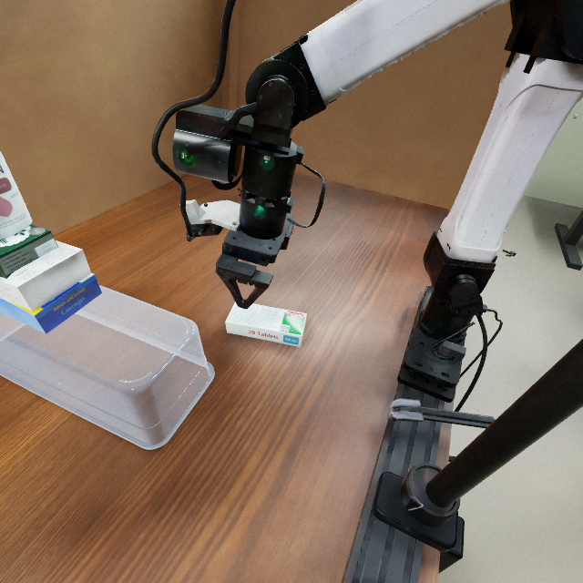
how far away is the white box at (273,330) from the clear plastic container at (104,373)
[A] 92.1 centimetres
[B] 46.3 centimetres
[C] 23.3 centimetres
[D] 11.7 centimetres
C
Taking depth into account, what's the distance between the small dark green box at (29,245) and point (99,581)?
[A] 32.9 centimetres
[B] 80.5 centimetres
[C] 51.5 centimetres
A
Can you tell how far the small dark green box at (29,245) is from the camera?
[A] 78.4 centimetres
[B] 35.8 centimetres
B
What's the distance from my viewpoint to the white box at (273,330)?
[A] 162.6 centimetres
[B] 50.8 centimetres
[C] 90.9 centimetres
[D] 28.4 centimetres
B
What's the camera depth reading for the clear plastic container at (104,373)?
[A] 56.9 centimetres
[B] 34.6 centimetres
B
